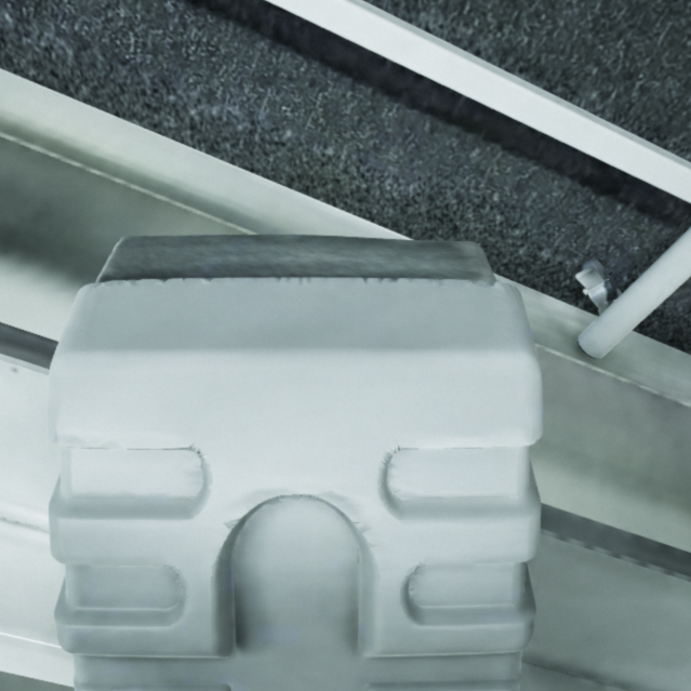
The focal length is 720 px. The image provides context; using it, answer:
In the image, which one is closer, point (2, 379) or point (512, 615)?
point (512, 615)

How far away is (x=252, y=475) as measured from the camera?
7.6 centimetres

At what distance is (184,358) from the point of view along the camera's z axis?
7.8cm

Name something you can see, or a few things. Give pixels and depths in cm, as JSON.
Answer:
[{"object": "eraser", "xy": [302, 437], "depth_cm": 7.6}]

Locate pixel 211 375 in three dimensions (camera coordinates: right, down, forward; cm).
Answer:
(-1.4, 0.3, 7.7)

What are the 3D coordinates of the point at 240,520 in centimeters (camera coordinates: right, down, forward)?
(-1.1, 1.9, 7.7)

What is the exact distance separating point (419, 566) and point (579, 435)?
2.495ft

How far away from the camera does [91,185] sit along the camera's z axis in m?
0.729

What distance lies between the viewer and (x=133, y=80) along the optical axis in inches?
30.97

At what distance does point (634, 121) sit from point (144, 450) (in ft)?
2.697

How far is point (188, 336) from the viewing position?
0.080 metres

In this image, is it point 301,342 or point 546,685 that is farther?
point 546,685

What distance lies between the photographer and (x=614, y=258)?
2.981ft

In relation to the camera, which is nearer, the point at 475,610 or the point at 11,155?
the point at 475,610

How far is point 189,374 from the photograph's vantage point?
7.7 centimetres

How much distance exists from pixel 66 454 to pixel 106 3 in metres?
0.776

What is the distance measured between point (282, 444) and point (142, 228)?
682mm

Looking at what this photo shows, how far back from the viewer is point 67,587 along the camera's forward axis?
0.078 metres
